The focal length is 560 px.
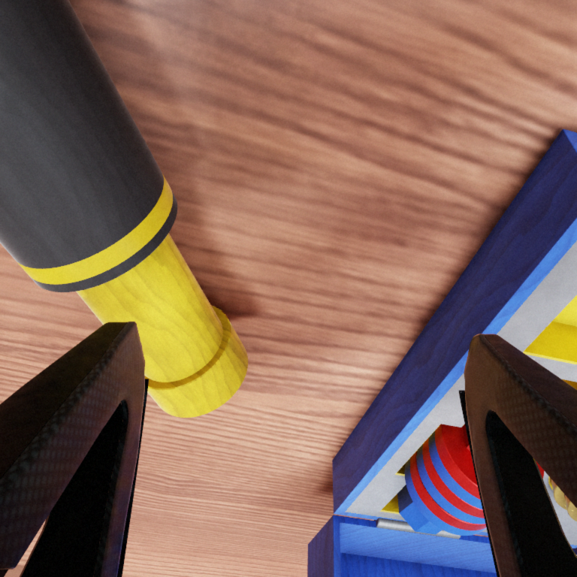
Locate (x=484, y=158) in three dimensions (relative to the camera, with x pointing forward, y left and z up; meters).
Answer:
(0.144, -0.051, 0.034)

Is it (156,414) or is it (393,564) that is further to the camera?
(393,564)

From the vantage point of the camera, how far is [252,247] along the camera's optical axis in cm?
16.9

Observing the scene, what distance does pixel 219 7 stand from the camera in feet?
0.391

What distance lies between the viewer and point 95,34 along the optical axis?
0.124 m

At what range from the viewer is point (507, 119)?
0.445 feet

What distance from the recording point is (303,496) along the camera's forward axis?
0.295 meters

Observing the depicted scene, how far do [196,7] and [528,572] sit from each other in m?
0.123

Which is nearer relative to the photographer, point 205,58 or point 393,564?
point 205,58

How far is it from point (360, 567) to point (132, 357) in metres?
0.217

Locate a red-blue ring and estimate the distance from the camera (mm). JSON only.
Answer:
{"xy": [425, 508], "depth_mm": 201}

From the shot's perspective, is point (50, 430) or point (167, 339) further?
point (167, 339)

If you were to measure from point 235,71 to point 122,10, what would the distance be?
2.7cm

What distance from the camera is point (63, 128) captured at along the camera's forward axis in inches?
4.07

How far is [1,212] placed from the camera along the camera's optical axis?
110 mm

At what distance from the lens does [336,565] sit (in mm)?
230

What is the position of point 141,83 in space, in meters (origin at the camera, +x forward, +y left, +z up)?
(0.132, 0.035, 0.049)

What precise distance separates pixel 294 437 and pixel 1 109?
0.190 metres
